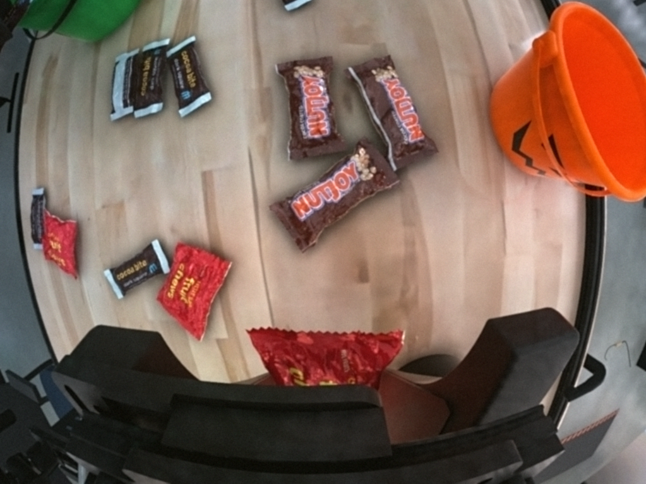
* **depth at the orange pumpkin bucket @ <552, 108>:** 0.123 meters
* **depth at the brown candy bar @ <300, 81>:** 0.194 meters
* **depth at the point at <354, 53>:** 0.208 meters
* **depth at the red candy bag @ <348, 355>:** 0.118 meters
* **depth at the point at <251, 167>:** 0.224 meters
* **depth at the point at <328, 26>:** 0.203 meters
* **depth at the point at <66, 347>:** 0.256 meters
